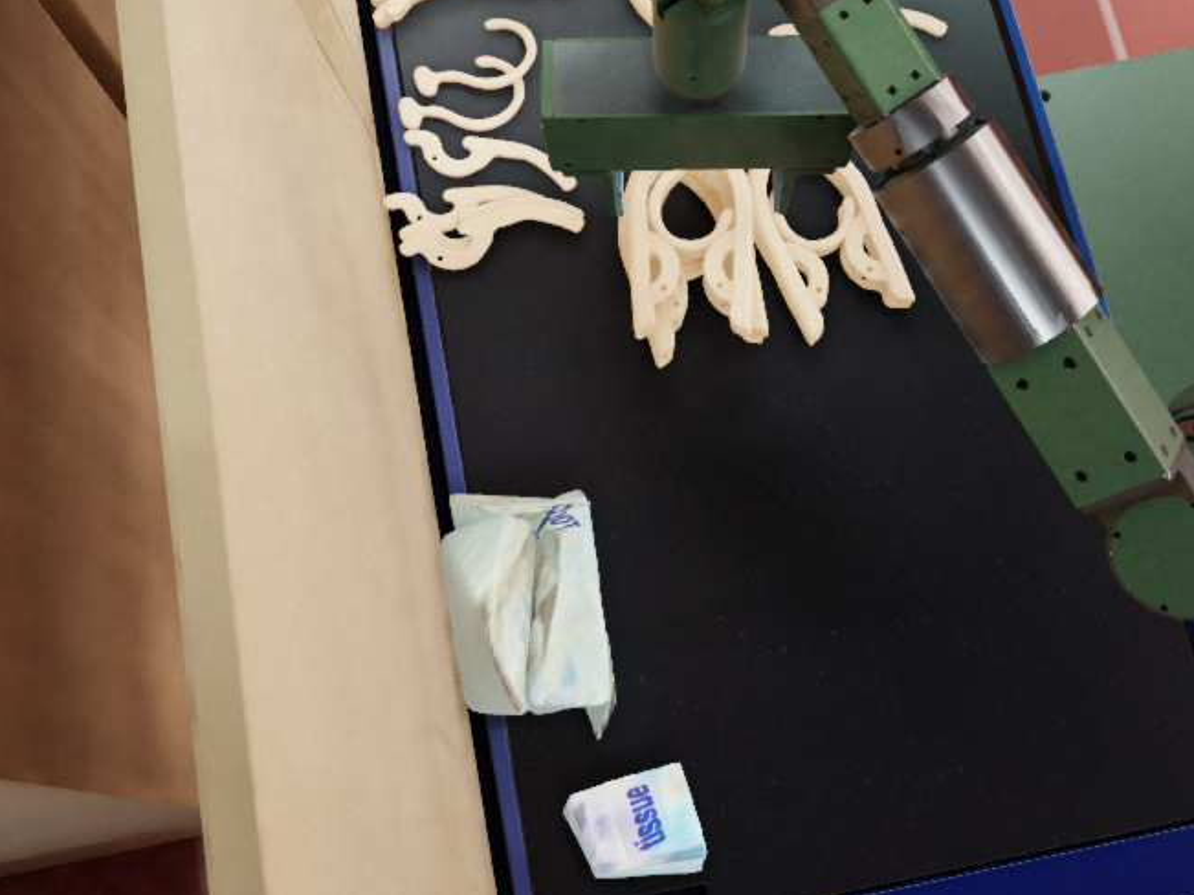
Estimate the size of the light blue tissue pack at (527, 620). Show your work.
Real size ≈ 12.0 cm
Edge pixels: (510, 497), (541, 714)
Apparent size = sqrt((541 - 510)^2 + (714 - 497)^2) = 219 px
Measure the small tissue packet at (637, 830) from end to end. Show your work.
Real size ≈ 6.4 cm
Edge pixels: (581, 848), (696, 813)
Apparent size = sqrt((696 - 581)^2 + (848 - 813)^2) = 120 px
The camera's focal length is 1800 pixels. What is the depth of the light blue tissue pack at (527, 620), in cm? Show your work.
Distance = focal length * real size / apparent size = 1800 * 12.0 / 219 = 98.6 cm
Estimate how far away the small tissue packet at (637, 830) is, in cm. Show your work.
Distance = focal length * real size / apparent size = 1800 * 6.4 / 120 = 96.0 cm
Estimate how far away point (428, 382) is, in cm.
109.3
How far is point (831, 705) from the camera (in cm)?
100.5
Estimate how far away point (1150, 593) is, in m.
0.78
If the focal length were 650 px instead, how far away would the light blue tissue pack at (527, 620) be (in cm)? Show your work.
Distance = focal length * real size / apparent size = 650 * 12.0 / 219 = 35.6 cm
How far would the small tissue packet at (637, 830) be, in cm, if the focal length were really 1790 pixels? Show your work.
Distance = focal length * real size / apparent size = 1790 * 6.4 / 120 = 95.5 cm
